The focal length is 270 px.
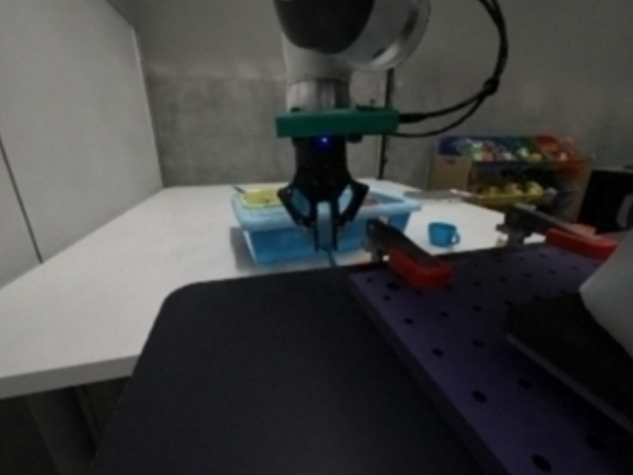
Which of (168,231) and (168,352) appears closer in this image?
(168,352)

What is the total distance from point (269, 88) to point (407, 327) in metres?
1.43

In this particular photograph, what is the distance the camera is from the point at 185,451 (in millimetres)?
109

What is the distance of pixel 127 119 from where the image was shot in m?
0.93

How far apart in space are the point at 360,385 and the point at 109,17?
1299mm

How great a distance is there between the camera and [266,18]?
46.85 inches

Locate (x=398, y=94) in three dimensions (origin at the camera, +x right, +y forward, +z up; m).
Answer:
(0.463, 1.493, 0.828)

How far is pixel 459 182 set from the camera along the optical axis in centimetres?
145.6

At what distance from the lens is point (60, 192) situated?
577mm

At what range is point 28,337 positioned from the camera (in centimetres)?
32.6

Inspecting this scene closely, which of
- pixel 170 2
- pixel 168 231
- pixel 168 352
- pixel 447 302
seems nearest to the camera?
pixel 168 352

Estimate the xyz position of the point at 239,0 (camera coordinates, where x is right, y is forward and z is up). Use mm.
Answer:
(-353, 1140, 1091)

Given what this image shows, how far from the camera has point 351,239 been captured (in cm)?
55.9

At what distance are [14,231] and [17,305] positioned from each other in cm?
16.7

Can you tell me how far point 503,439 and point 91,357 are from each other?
1.256 ft

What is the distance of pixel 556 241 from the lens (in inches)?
10.83

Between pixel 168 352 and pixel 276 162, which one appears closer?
pixel 168 352
